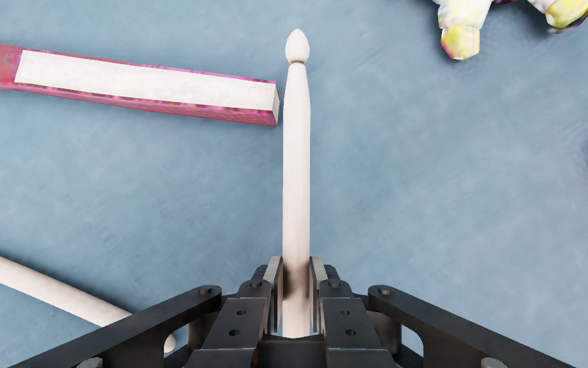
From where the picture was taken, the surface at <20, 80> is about 0.184 m away.
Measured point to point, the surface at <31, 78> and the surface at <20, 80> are 0.009 m apart.
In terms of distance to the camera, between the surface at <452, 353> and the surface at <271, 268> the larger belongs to the surface at <271, 268>.
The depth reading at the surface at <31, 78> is 0.182 m.
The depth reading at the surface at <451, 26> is 0.181 m.
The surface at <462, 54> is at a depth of 0.185 m.
